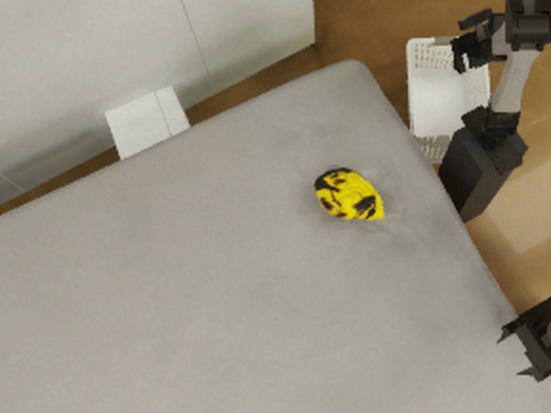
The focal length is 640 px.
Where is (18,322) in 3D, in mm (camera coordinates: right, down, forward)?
(-703, 318, 1714)

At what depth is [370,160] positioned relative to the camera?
177.9cm

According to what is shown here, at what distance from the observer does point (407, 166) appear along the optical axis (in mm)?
1765

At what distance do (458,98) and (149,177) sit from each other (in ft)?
4.073

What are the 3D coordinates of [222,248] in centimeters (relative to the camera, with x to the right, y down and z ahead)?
(-14.5, 11.5, 173.4)

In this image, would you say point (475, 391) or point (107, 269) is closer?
point (475, 391)

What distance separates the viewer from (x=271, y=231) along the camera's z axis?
5.701 feet

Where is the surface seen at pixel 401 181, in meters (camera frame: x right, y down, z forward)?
(0.338, -0.065, 1.752)

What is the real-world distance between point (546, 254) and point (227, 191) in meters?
1.158

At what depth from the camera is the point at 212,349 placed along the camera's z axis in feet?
5.402

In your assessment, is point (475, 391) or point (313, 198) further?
point (313, 198)

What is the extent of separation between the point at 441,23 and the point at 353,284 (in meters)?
1.329

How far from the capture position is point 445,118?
2.407 metres

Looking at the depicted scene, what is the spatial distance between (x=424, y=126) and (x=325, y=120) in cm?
70.6

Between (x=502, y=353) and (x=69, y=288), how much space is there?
1142mm

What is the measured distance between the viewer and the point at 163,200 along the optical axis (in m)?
1.794

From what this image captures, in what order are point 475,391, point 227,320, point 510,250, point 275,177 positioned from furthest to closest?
point 510,250 → point 275,177 → point 227,320 → point 475,391

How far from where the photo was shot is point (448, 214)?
171.3cm

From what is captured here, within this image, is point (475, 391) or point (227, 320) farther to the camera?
point (227, 320)

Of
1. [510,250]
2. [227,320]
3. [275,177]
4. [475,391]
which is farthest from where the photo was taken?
[510,250]

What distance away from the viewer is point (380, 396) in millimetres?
1574

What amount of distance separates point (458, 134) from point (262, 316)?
2.399 ft

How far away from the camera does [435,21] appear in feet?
8.355
